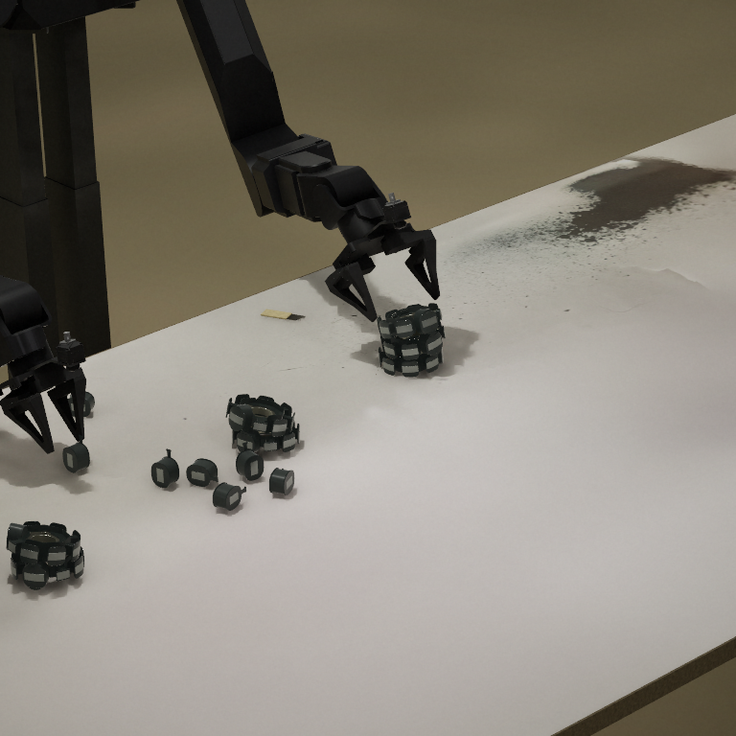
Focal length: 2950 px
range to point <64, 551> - 3.4 meters
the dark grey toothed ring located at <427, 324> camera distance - 3.9 meters
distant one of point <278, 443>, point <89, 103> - point <89, 103>
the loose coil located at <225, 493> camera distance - 3.5 meters
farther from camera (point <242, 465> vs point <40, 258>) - point <40, 258>
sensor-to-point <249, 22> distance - 4.2 meters
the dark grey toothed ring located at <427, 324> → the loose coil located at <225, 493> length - 0.4 meters
